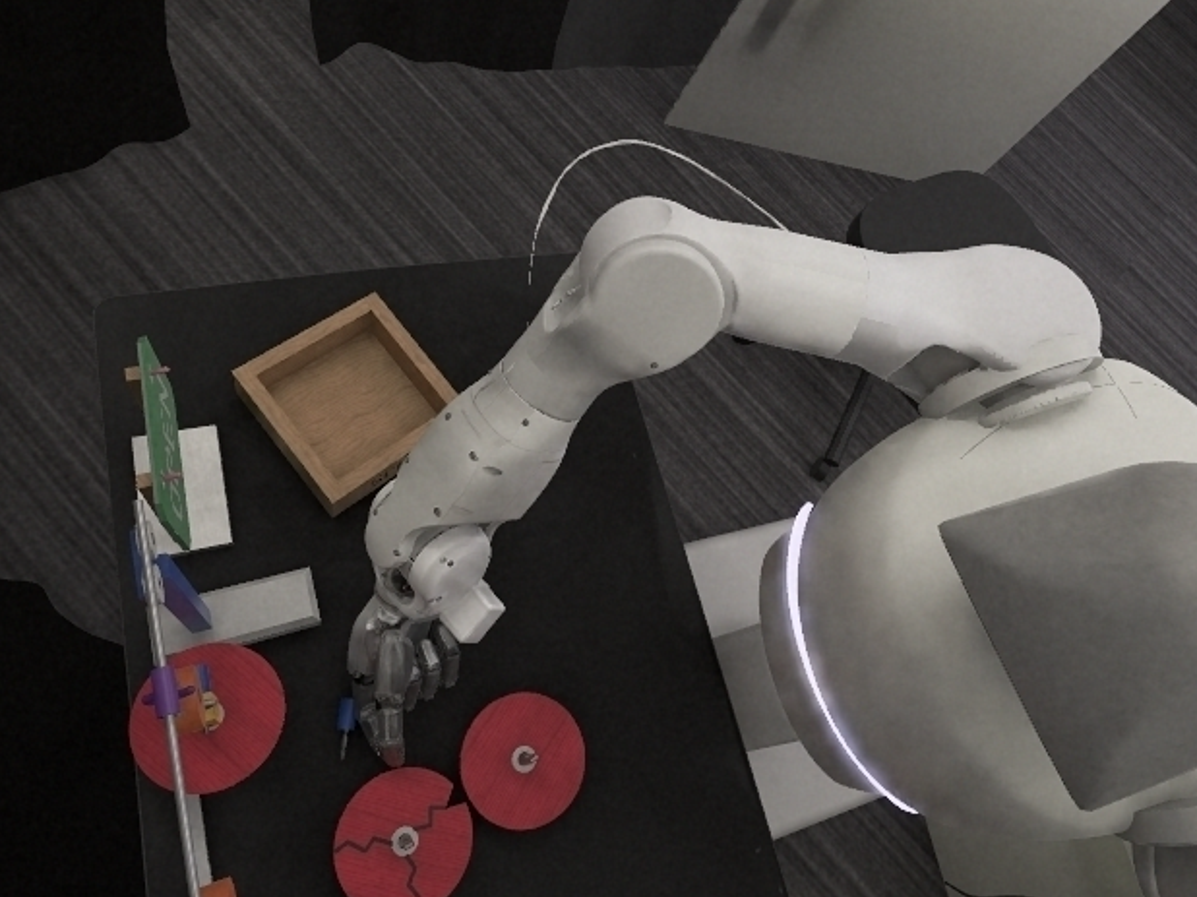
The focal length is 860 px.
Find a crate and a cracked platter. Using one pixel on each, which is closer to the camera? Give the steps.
Crate: pixel (378, 398), depth ≈ 99.1 cm
Cracked platter: pixel (378, 853), depth ≈ 78.1 cm
Comparison: 78.1 < 99.1
Closer to the camera: cracked platter
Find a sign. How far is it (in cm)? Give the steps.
Position in the image: (165, 434)
Edge pixels: (151, 349), (174, 540)
Size in pixels = √((174 − 151)² + (540 − 349)²) = 192 px
Actual size ≈ 17.1 cm
Depth = focal length × actual size / size in pixels = 860 × 17.1 / 192 = 76.6 cm
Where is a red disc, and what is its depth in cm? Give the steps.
Position in the image: (537, 729)
Edge pixels: (459, 760), (584, 760)
Size in pixels = 584 − 459 = 125 px
Actual size ≈ 12.4 cm
Depth = focal length × actual size / size in pixels = 860 × 12.4 / 125 = 85.3 cm
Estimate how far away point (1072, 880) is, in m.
1.41
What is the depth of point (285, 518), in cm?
91.8
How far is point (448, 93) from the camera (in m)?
2.13
